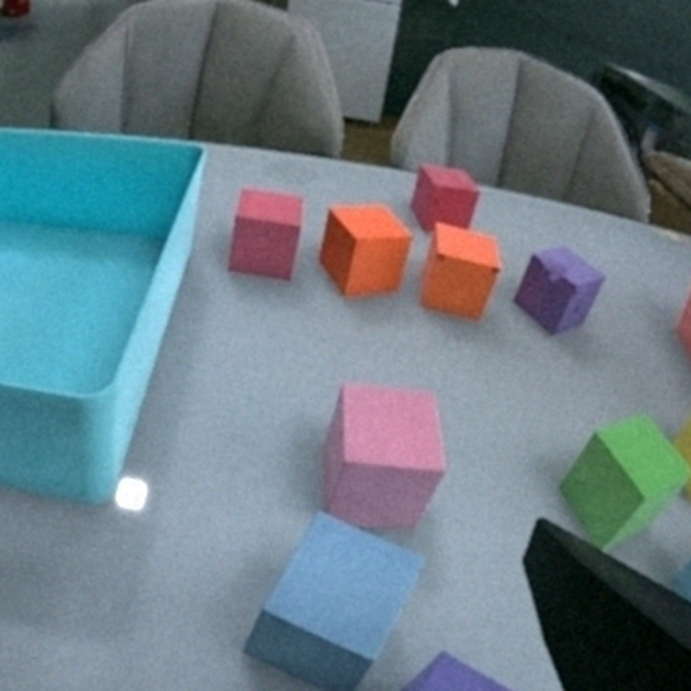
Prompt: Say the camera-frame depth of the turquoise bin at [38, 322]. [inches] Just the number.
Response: 16.8

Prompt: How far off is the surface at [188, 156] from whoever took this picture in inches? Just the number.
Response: 20.0

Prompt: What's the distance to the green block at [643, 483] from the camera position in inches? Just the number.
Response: 13.9

